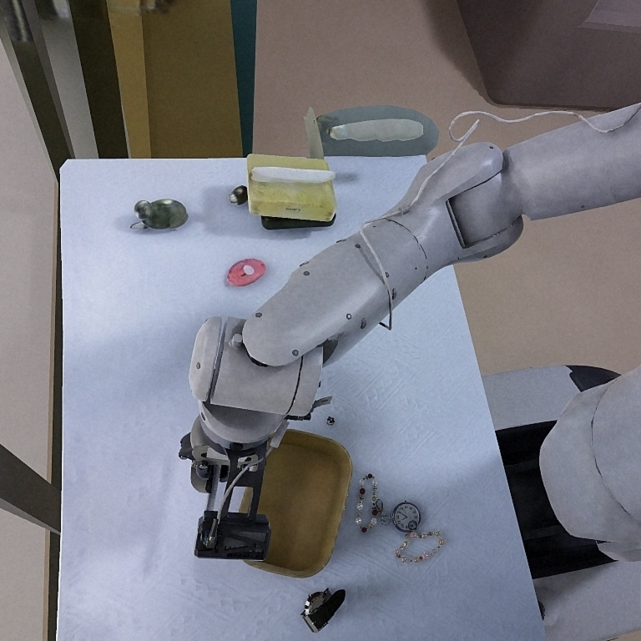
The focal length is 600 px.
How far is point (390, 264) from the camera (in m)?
0.56
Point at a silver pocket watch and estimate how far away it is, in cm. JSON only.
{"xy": [404, 514], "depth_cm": 81.9}
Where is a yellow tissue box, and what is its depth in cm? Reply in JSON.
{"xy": [285, 175], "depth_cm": 87.0}
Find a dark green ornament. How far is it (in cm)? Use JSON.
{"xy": [177, 211], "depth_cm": 88.0}
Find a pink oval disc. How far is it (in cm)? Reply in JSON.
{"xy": [248, 270], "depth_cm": 89.5}
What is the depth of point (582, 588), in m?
1.24
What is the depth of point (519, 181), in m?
0.64
